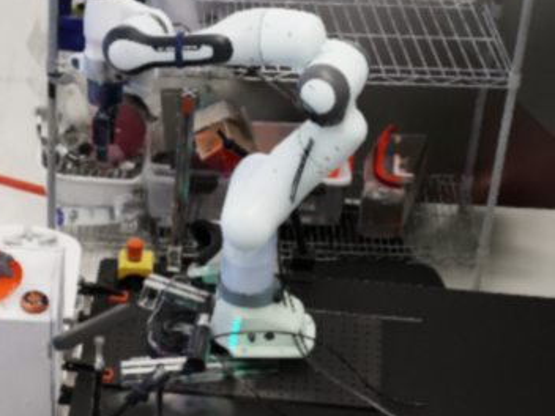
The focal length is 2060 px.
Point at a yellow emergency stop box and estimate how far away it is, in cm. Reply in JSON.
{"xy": [128, 271], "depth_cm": 455.3}
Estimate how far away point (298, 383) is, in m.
4.35
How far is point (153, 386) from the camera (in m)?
4.02
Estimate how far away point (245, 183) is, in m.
4.11
